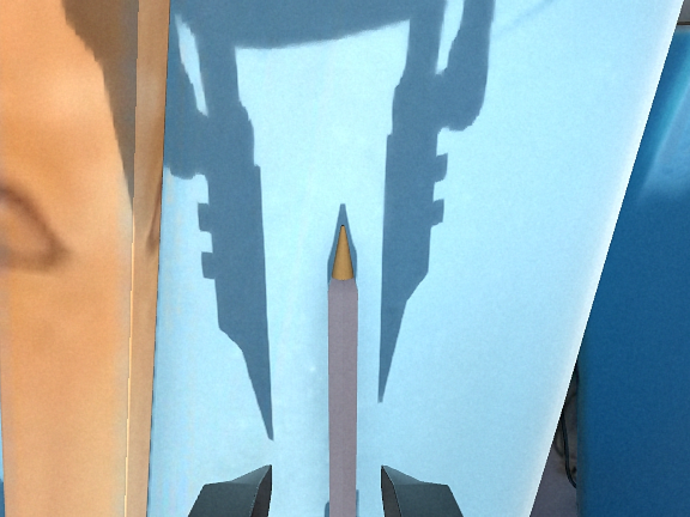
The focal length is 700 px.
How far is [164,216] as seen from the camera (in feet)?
0.548

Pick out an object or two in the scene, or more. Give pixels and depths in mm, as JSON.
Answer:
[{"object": "pen", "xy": [344, 357], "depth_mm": 173}]

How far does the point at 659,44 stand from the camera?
0.213m

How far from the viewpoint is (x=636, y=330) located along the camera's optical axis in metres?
0.716

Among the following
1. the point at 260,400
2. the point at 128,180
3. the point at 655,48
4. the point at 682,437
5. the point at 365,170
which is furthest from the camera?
the point at 682,437

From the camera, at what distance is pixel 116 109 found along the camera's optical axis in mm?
133

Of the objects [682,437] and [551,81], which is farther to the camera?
[682,437]

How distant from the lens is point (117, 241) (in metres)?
0.143

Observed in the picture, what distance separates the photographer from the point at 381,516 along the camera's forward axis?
21.6cm

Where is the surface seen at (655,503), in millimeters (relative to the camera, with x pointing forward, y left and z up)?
(786, -344, -271)

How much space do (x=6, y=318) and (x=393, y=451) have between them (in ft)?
0.370

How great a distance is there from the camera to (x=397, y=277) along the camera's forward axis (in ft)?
0.592

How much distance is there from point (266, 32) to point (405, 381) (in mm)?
101

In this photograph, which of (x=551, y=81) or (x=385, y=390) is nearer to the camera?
(x=551, y=81)

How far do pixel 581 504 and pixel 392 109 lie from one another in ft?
2.478

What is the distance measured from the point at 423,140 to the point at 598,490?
0.724m

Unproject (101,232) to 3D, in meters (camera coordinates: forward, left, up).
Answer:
(0.142, 0.050, 0.005)

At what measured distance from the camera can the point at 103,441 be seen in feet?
0.527
